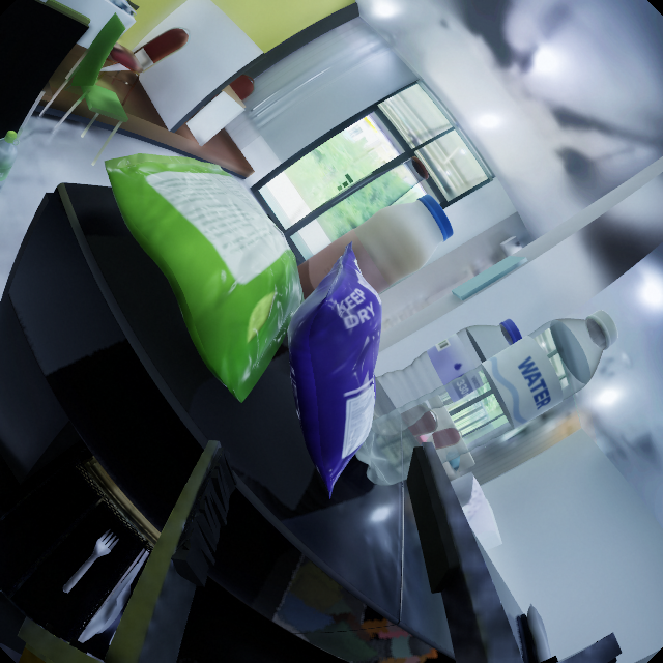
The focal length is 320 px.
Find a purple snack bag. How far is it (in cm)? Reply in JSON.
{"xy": [346, 363], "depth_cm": 15.5}
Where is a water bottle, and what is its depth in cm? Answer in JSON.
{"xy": [495, 397], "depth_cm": 20.3}
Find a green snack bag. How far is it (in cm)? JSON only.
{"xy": [239, 283], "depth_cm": 13.0}
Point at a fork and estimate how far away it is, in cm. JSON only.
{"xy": [101, 547], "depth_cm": 28.8}
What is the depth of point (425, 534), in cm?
7.9
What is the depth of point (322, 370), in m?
0.150
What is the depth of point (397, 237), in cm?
24.2
